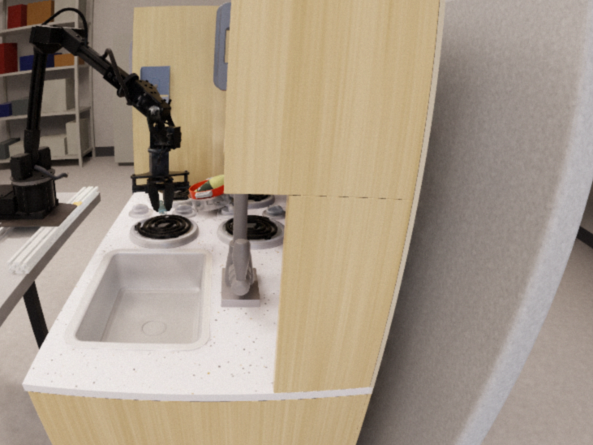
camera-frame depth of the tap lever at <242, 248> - 0.48 m
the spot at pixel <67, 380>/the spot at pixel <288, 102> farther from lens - the spot at pixel <67, 380>
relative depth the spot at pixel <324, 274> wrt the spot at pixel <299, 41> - 0.08 m
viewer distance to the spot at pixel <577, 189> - 0.26 m
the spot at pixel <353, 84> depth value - 0.29 m
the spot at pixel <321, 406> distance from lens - 0.41 m
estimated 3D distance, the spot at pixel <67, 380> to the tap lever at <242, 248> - 0.26 m
